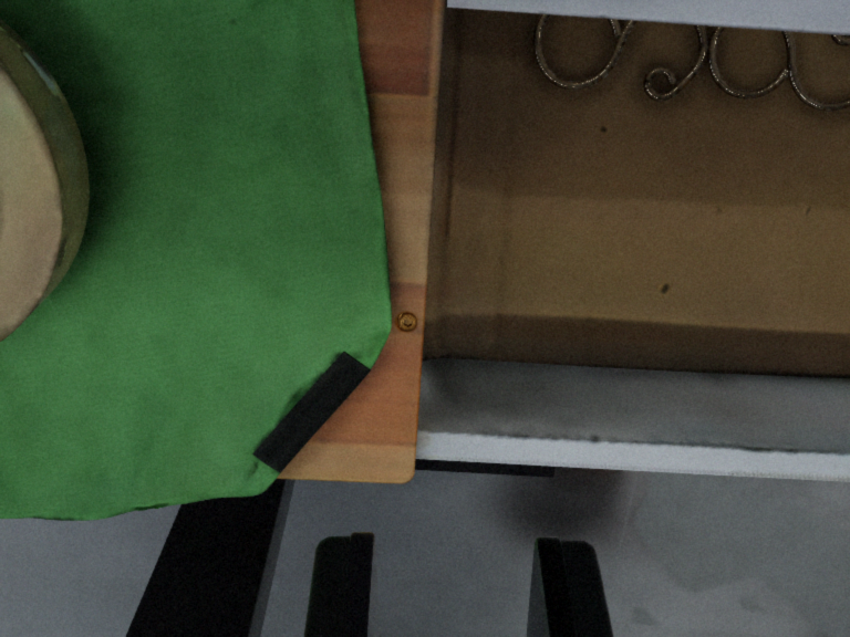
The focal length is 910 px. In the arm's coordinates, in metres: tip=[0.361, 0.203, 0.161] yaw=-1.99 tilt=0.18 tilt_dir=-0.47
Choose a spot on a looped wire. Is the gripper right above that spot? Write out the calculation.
Looped wire: pixel (591, 80)
Going straight down, the gripper lands at: (431, 216)
Error right in the image ≈ 0.066 m
Error up in the image ≈ 0.029 m
Image right, in the arm's axes = (cos(yaw), sin(yaw)) = (cos(-1.99), sin(-1.99)) = (-0.407, -0.913)
Image up, in the arm's axes = (-sin(yaw), cos(yaw)) = (0.913, -0.407)
Move = error right × image right + error up × image up = 0.066 × (-0.407, -0.913) + 0.029 × (0.913, -0.407) = (0.000, -0.072) m
New position = tip + move = (0.361, 0.203) + (0.000, -0.072) = (0.361, 0.131) m
Length of the move = √(0.000² + (-0.072)²) = 0.072 m
Lined up (within 0.02 m)? 0.072 ≥ 0.02, so no
